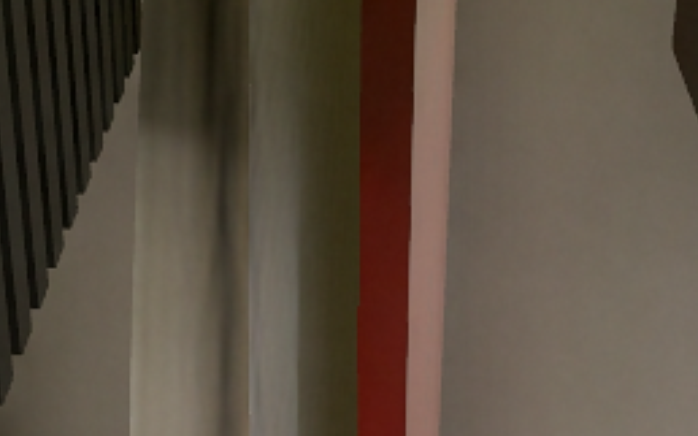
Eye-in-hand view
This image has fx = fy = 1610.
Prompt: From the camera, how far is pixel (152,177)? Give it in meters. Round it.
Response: approx. 0.11 m

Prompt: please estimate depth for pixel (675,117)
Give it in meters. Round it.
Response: approx. 0.15 m

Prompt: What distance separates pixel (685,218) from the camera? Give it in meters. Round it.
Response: approx. 0.16 m

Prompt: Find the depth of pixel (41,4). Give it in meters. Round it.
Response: approx. 0.08 m

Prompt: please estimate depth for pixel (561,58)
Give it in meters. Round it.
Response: approx. 0.15 m

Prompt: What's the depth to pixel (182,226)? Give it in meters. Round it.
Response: approx. 0.11 m

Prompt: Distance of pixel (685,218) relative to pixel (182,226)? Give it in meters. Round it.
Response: approx. 0.06 m

